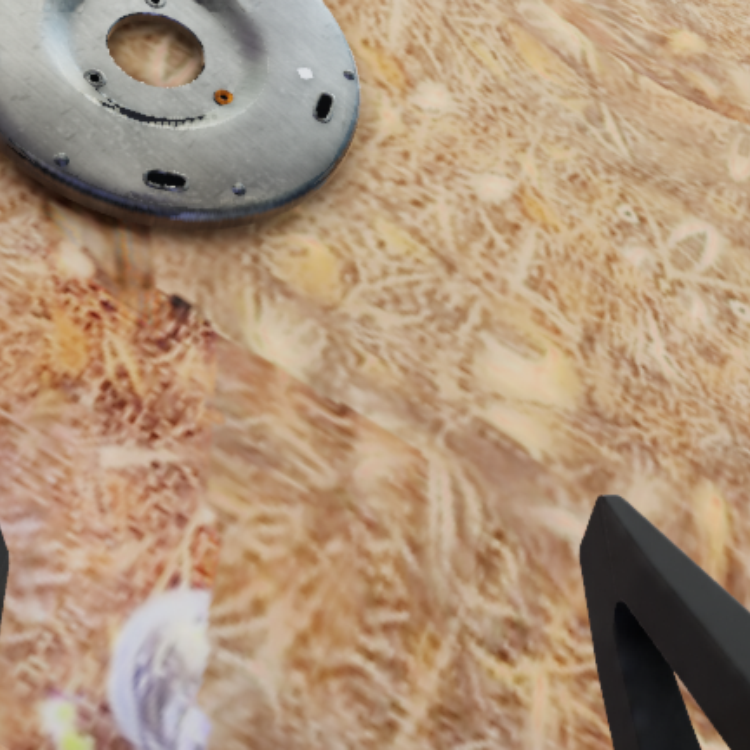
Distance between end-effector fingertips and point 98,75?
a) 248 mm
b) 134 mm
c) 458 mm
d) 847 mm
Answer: a) 248 mm
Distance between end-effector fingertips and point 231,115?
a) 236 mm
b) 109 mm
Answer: a) 236 mm
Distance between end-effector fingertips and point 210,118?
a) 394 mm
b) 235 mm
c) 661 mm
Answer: b) 235 mm
